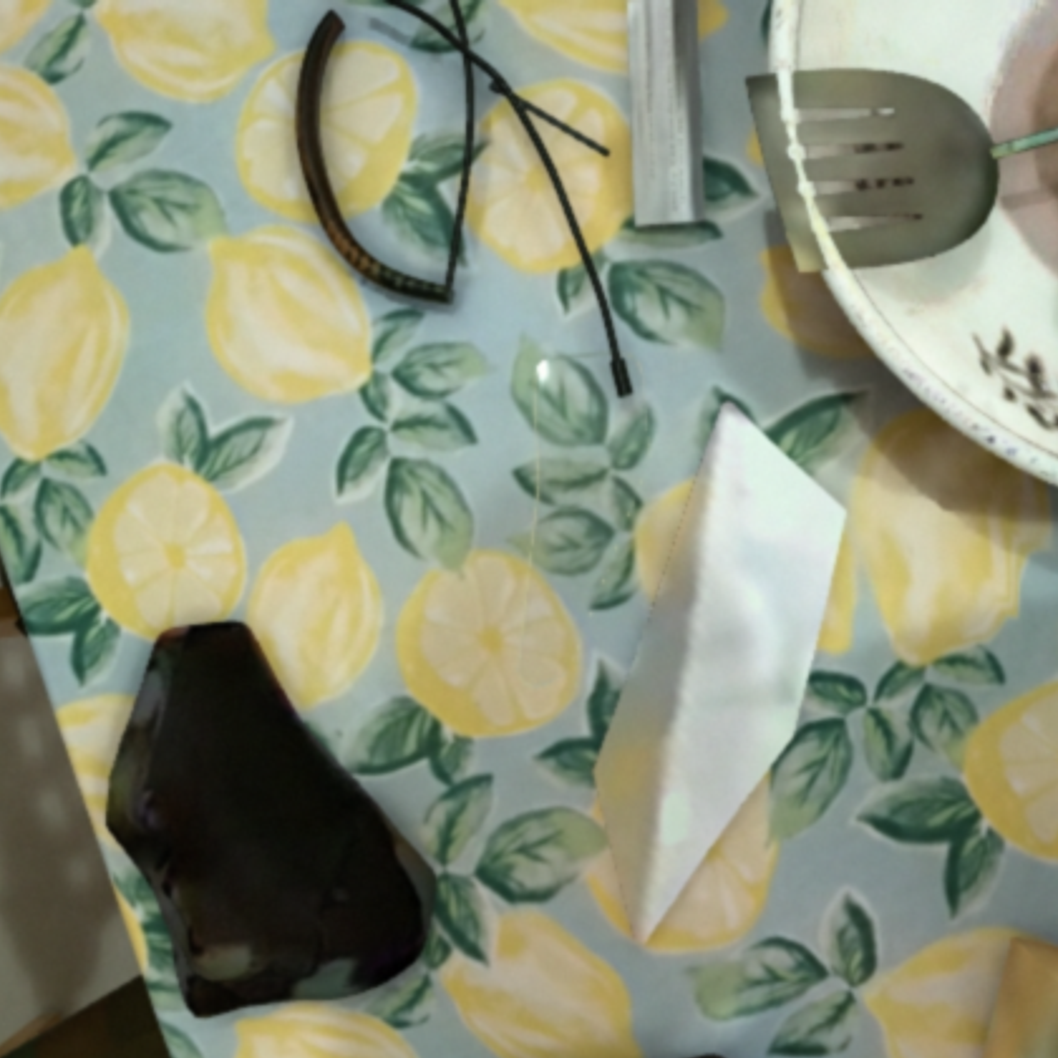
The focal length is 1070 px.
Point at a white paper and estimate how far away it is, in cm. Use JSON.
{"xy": [656, 751], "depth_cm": 44.6}
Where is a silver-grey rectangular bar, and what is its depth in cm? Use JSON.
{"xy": [663, 119], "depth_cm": 43.9}
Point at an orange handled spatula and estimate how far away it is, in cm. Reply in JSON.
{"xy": [938, 137], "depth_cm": 37.8}
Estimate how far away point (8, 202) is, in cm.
49.4
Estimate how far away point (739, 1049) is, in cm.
44.5
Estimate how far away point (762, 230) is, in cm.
43.8
